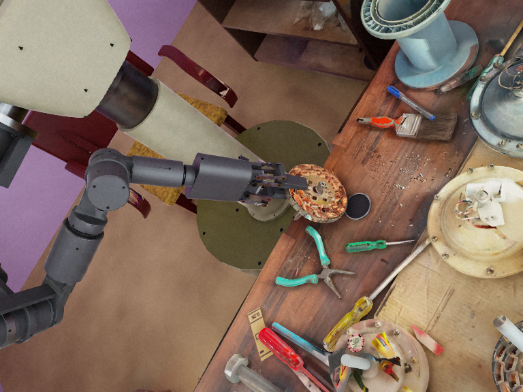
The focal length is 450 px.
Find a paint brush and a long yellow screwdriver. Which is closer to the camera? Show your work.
Paint brush: at (408, 126), depth ≈ 87.7 cm
Long yellow screwdriver: at (344, 324), depth ≈ 78.9 cm
Compare the depths: 78.9 < 87.7
Closer: long yellow screwdriver
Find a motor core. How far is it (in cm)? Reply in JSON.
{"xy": [327, 189], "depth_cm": 88.7}
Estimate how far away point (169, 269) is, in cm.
223.5
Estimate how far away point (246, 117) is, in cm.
234.0
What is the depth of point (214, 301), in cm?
199.4
